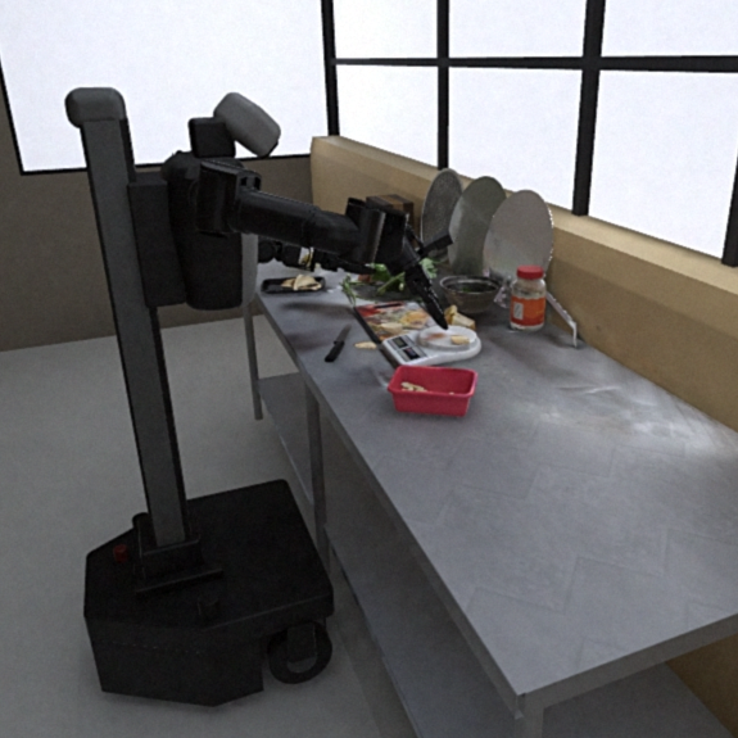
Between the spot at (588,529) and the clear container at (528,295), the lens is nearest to the spot at (588,529).
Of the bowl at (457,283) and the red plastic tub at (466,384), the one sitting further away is the bowl.
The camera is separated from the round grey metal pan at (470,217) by 2.36 metres.
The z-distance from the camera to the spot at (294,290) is 2.30 metres.
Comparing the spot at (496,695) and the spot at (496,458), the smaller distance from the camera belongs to the spot at (496,458).
